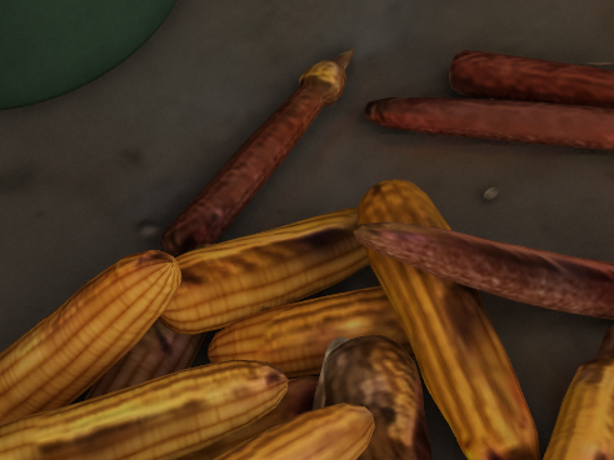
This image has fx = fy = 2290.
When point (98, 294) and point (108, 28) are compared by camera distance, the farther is point (108, 28).
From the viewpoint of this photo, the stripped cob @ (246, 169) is 1.36 m away.
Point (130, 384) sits 1.26 m from the camera.
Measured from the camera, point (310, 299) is 1.28 m away.
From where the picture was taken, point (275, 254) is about 1.28 m away.
